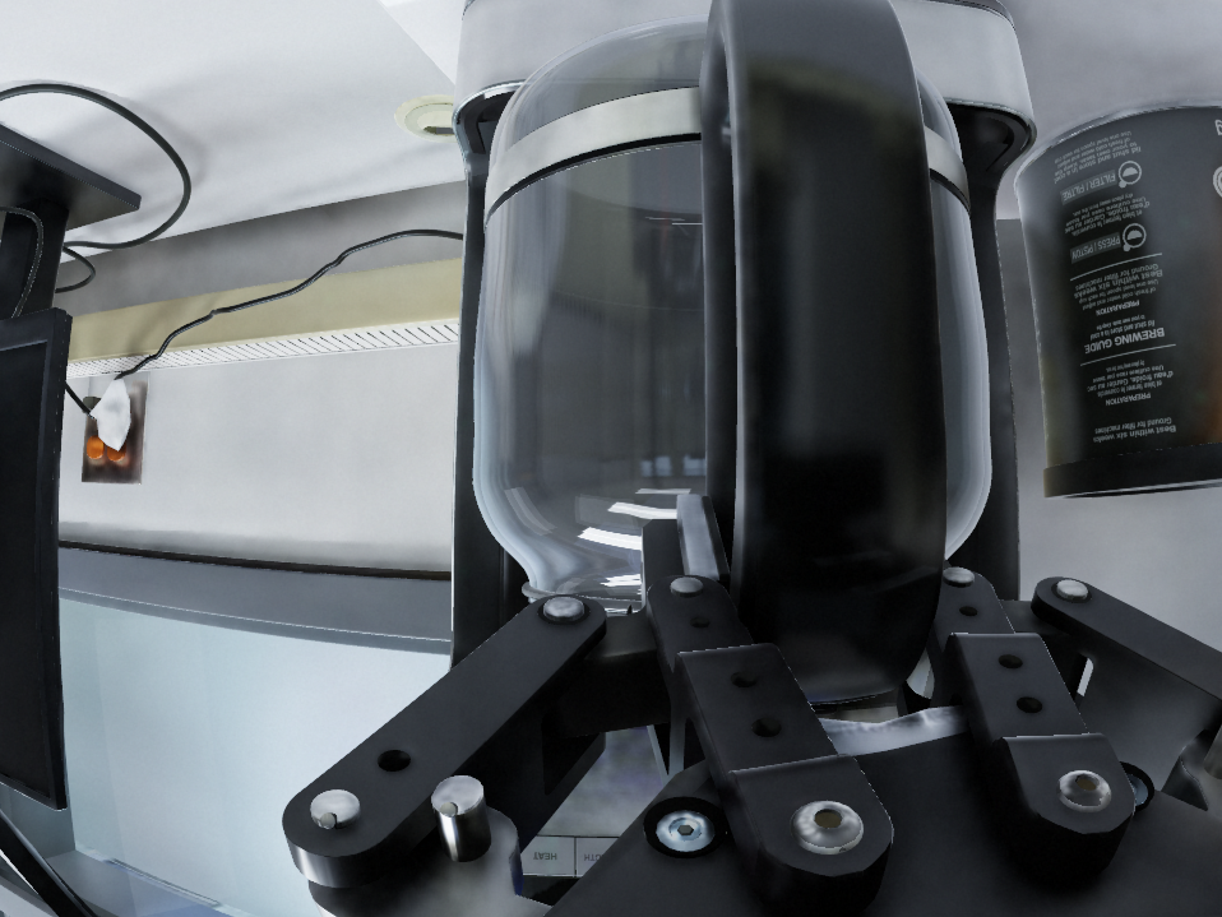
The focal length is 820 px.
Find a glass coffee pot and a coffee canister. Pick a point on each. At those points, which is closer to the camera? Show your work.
Glass coffee pot: at (734, 311), depth ≈ 16.5 cm
Coffee canister: at (1197, 342), depth ≈ 28.1 cm
Depths: 16.5 < 28.1
Closer to the camera: glass coffee pot
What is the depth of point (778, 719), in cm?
8.1
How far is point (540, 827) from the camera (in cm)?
10.1
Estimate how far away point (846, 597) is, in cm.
10.6
